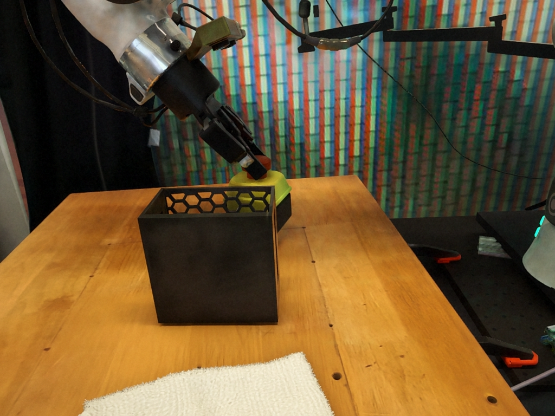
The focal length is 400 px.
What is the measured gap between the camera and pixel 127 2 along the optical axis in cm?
39.9

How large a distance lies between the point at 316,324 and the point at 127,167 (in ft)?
2.244

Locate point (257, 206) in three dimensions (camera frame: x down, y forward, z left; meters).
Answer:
(-0.003, 0.539, 0.027)

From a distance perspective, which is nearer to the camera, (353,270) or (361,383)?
(361,383)

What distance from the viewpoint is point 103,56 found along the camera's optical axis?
2.680ft

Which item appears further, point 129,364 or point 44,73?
point 44,73

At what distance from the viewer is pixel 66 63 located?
0.844 m

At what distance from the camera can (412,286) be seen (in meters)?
0.496

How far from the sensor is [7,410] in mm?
359

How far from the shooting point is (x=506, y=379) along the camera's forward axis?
487mm

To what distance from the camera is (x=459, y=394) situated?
0.354 m

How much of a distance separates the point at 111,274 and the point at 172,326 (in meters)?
0.154

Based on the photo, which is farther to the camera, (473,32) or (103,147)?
(103,147)

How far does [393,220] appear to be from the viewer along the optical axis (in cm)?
87.7

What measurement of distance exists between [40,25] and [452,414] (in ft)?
3.163

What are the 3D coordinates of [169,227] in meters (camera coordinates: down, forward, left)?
(0.019, 0.396, 0.106)

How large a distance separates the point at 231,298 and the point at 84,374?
0.519 ft
